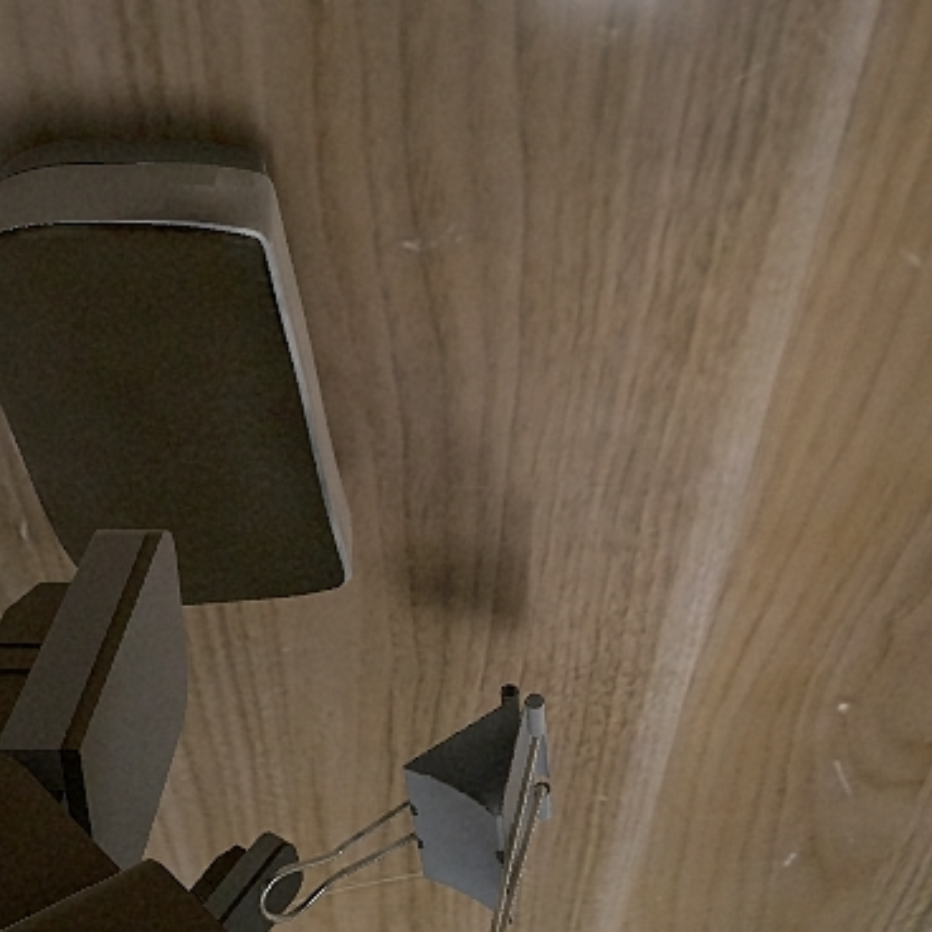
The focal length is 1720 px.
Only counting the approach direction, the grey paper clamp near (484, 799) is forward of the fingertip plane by 17 cm.
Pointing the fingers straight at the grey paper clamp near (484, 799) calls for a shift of 2 cm to the left and 17 cm down.
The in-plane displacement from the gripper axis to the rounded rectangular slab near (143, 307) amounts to 8 cm to the left and 3 cm down.
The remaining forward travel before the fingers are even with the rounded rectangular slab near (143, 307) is 14 cm.
